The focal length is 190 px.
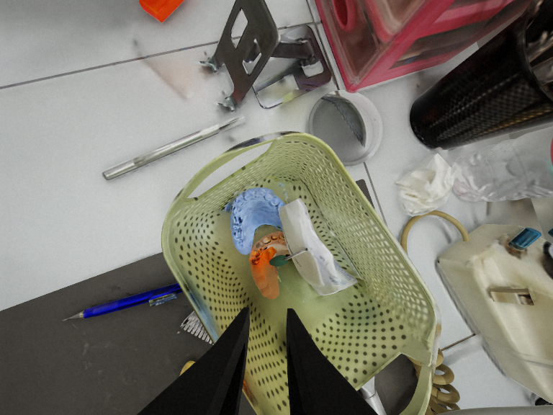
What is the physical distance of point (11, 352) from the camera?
169 millimetres

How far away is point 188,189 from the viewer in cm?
10.6

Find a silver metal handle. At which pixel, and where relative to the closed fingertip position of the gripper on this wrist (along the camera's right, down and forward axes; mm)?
(207, 134), offset (-65, -129, 92)

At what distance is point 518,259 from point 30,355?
0.456 m

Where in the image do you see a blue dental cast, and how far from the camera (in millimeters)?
(255, 199), 173 millimeters

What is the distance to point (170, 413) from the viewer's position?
0.132ft

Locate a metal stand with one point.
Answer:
(251, 47)

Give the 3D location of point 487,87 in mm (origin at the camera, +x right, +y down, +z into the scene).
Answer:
(163, -92, 147)

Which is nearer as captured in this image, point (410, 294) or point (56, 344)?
point (410, 294)

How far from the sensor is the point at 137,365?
0.180 m

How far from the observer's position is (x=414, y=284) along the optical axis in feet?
0.405

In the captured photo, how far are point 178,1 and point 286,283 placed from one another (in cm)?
31.0

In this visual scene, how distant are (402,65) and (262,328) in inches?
11.31

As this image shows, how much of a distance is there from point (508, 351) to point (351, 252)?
0.690 ft

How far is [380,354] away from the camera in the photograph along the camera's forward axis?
13.3cm

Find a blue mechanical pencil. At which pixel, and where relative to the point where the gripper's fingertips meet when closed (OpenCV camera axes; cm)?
(100, 310), offset (-15.2, 3.4, 7.2)

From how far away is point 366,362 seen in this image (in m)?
0.134

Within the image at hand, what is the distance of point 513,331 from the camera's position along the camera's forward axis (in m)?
0.186

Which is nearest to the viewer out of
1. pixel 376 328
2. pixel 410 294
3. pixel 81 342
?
pixel 410 294

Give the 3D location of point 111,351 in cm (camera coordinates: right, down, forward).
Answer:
(-15.3, 13.4, 17.8)

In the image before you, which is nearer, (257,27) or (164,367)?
(257,27)
